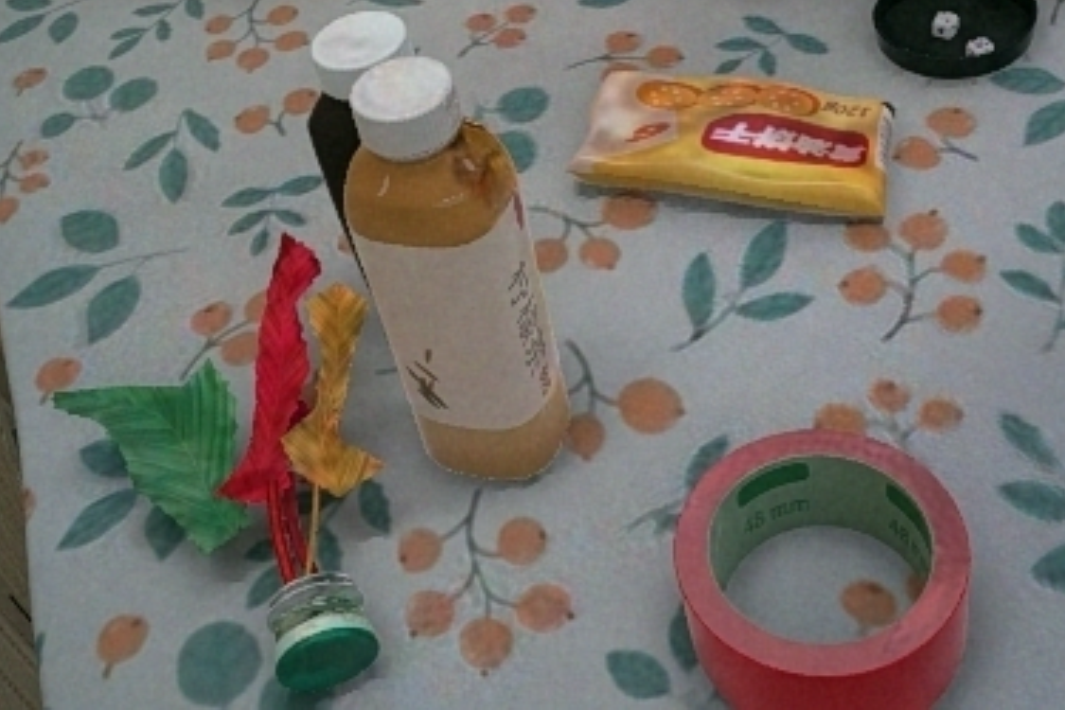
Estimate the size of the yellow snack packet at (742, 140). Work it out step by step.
Physical size ≈ 15.1 cm
Opposite edges: (588, 120), (888, 159)
Size in the image = √((888 - 588)² + (159 - 120)²) = 303 px
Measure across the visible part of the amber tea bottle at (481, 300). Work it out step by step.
Physical size ≈ 6.3 cm
Opposite edges: (383, 325), (542, 285)
Size in the image = √((542 - 383)² + (325 - 285)²) = 164 px
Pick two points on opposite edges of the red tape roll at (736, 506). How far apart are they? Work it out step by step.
Physical size ≈ 9.8 cm
Opposite edges: (676, 569), (967, 569)
Size in the image = 967 - 676 = 291 px
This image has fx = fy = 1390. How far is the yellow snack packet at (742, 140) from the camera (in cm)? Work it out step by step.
Distance = focal length · physical size / size in the image = 1390 · 15.1 / 303 = 69.3 cm
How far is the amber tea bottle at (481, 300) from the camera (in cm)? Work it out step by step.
Distance = focal length · physical size / size in the image = 1390 · 6.3 / 164 = 53.4 cm
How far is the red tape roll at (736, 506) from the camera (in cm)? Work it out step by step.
Distance = focal length · physical size / size in the image = 1390 · 9.8 / 291 = 46.8 cm
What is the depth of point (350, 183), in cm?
50.1
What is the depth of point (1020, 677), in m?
0.49
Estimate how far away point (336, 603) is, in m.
0.52
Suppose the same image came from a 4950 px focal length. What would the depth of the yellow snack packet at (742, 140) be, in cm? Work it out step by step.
Distance = focal length · physical size / size in the image = 4950 · 15.1 / 303 = 246.7 cm
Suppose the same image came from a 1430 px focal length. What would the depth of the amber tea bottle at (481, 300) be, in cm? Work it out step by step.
Distance = focal length · physical size / size in the image = 1430 · 6.3 / 164 = 54.9 cm
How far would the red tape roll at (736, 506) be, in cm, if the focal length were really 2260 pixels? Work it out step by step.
Distance = focal length · physical size / size in the image = 2260 · 9.8 / 291 = 76.1 cm
